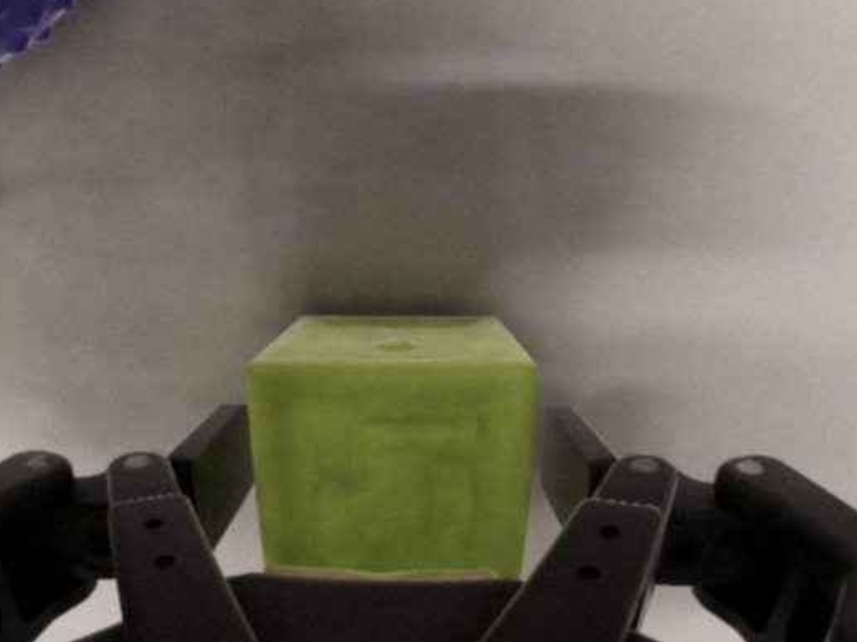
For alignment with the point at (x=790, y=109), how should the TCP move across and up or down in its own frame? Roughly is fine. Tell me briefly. Move 0.13 m to the right and 0.09 m up.
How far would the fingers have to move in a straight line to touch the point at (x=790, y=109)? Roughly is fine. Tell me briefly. Around 0.16 m to the point at (x=790, y=109).
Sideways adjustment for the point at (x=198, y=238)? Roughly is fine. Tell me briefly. Maybe 0.06 m to the left.
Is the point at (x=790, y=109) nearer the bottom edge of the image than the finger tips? No.
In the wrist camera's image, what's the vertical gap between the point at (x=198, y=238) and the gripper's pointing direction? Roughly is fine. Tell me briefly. Shift 0.05 m up to line up.
